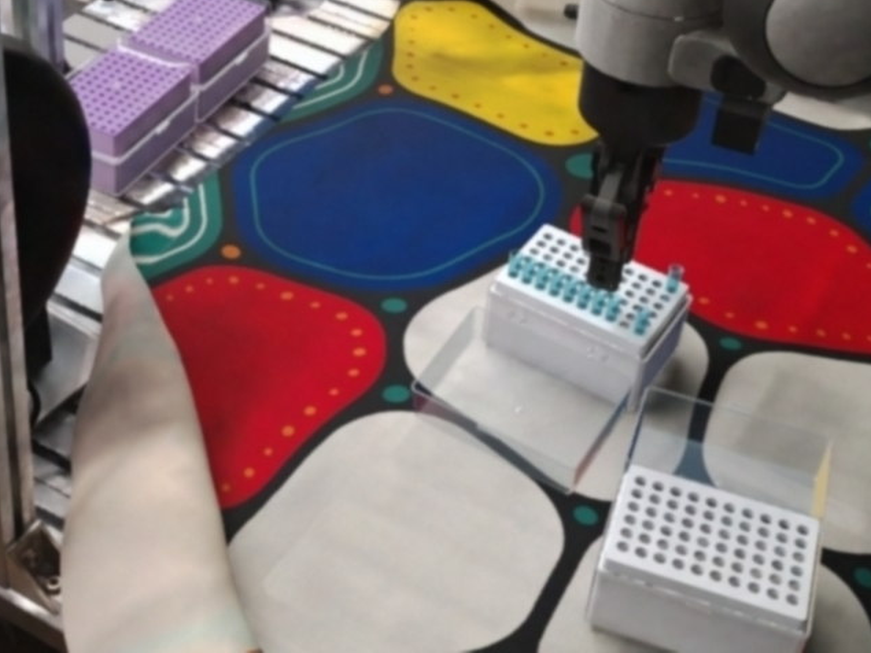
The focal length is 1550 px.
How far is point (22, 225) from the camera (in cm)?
98.4
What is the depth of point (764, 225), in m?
1.230
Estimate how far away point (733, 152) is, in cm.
131.0
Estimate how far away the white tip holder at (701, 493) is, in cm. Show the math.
Real size: about 12.0 cm
Edges: (610, 509), (821, 551)
Size in pixels = sqrt((821 - 610)^2 + (551 - 509)^2) = 215 px
Depth = focal length * real size / size in pixels = 1550 * 12.0 / 215 = 86.5 cm
